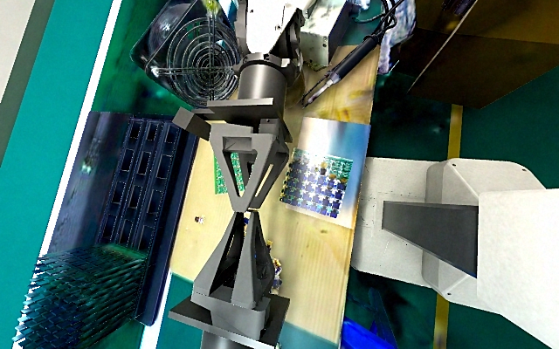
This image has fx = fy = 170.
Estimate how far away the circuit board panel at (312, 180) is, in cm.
31.5
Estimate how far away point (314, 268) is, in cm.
30.5
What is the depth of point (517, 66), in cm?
64.0
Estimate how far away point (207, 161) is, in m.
0.393
